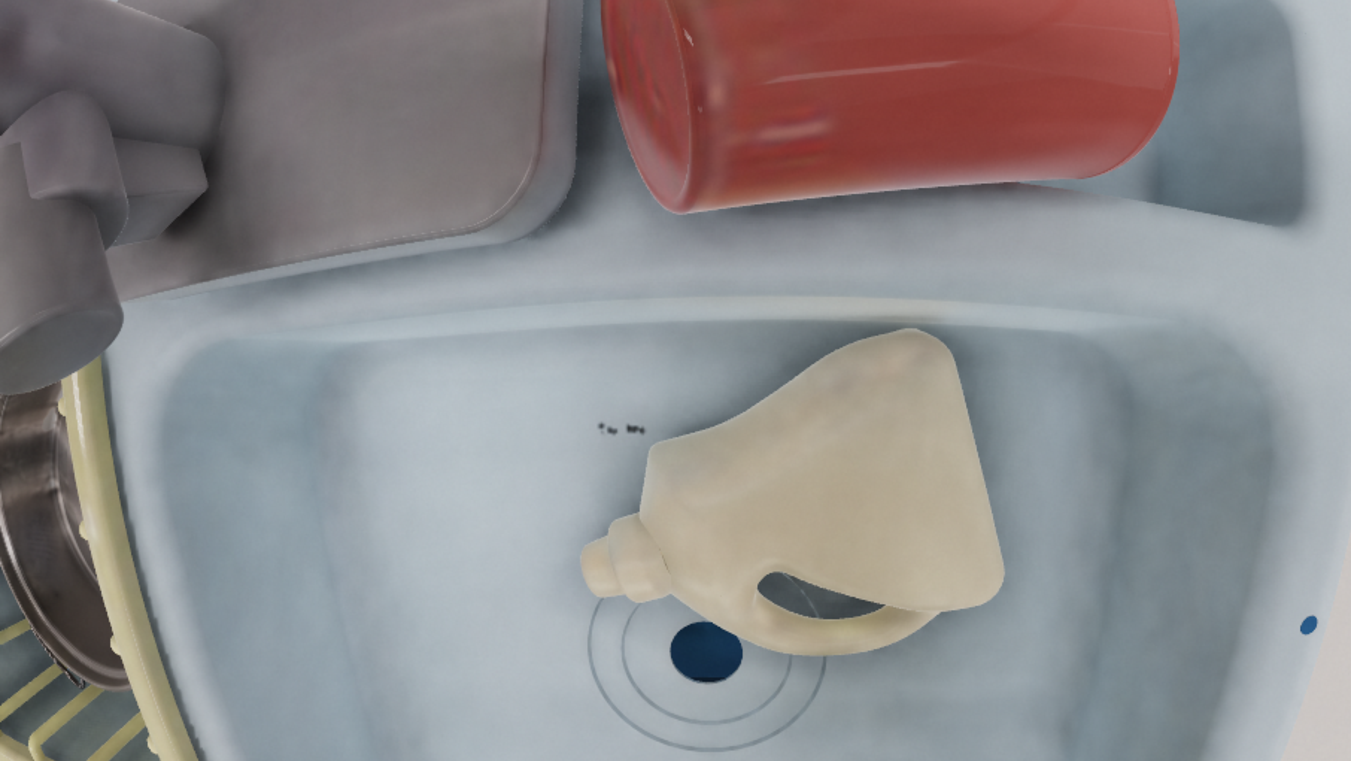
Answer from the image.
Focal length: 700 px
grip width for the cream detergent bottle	76 mm
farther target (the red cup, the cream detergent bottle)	the cream detergent bottle
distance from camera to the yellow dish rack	93 mm
